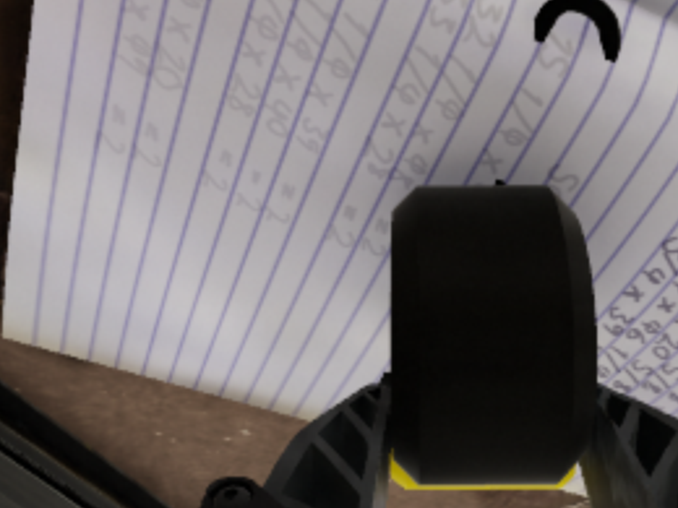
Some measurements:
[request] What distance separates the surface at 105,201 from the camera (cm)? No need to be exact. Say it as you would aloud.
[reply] nineteen centimetres
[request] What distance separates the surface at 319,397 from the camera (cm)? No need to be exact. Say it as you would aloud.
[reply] twenty-three centimetres
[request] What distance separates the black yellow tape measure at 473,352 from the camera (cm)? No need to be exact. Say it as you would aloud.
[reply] fourteen centimetres
